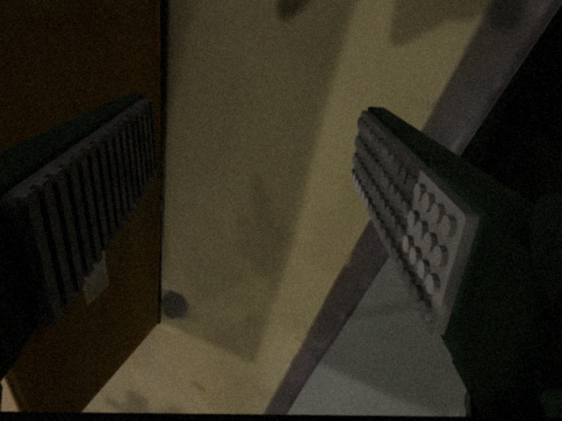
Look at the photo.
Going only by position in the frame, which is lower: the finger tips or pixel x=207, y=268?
In the frame, pixel x=207, y=268 appears lower than the finger tips.

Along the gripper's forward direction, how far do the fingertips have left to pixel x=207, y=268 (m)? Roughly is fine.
About 0.20 metres along the axis.

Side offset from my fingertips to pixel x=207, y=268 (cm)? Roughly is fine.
About 5 centimetres left.

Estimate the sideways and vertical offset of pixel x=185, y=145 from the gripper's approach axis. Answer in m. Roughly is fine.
Move 0.06 metres left and 0.06 metres down.

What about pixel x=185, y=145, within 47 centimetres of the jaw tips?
Yes

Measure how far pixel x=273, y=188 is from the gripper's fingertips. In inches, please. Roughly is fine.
7 inches.

